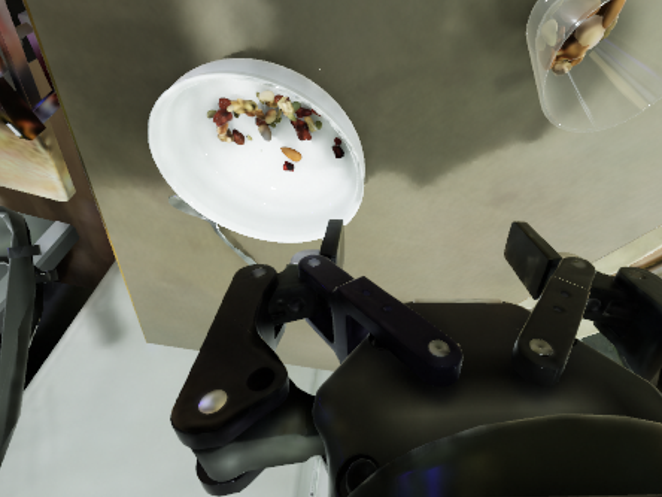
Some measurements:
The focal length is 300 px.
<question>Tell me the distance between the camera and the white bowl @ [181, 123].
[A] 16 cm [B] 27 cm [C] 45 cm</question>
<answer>B</answer>
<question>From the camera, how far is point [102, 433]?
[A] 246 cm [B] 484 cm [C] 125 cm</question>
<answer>C</answer>
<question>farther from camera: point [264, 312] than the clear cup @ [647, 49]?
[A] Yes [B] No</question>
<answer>B</answer>
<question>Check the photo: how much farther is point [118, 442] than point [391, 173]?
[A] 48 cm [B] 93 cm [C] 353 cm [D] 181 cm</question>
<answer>B</answer>
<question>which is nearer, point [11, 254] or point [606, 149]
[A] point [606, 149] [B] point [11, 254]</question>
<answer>B</answer>
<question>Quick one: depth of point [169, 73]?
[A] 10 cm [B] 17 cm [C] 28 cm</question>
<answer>C</answer>
